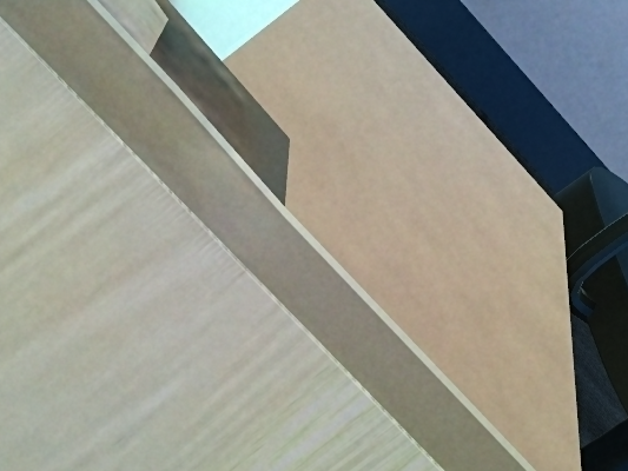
In camera coordinates, the surface at (215, 83) has a depth of 46cm.
From the lens, the surface at (272, 14) is about 54cm away.
The Euclidean distance from the surface at (257, 243) to the surface at (243, 200) measures 1cm.
